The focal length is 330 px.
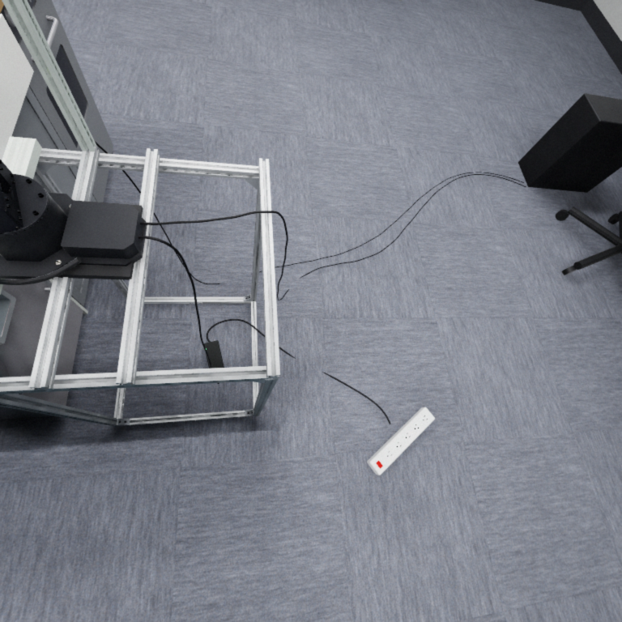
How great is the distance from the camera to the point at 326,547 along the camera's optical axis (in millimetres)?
1020

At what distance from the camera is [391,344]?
4.358ft

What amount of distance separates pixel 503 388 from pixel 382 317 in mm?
571

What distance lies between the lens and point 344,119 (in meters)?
1.795

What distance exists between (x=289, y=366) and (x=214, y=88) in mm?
1492

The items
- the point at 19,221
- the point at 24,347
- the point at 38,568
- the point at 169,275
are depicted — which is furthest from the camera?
the point at 169,275

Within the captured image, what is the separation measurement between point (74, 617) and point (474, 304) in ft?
5.593

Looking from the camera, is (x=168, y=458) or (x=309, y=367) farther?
(x=309, y=367)

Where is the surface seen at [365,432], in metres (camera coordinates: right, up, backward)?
(0.195, -0.436, -1.175)

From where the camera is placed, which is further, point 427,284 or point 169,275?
point 427,284

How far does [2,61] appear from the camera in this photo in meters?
0.700

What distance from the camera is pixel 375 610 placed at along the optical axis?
3.221 ft

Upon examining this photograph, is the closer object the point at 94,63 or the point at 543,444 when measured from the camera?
the point at 543,444

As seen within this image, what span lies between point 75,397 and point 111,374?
2.461ft

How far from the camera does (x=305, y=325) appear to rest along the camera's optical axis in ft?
4.225

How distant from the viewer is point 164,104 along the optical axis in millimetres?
1588

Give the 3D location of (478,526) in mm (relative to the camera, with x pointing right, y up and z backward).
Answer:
(573, -740, -1127)

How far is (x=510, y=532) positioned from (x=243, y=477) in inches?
37.13

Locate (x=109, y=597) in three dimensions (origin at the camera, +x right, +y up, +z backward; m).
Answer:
(-0.539, -0.767, -0.881)

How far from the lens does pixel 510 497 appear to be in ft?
3.890

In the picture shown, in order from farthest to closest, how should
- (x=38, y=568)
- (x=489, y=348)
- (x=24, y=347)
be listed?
(x=489, y=348)
(x=38, y=568)
(x=24, y=347)

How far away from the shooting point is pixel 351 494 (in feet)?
3.574

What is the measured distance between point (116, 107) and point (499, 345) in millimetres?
2040
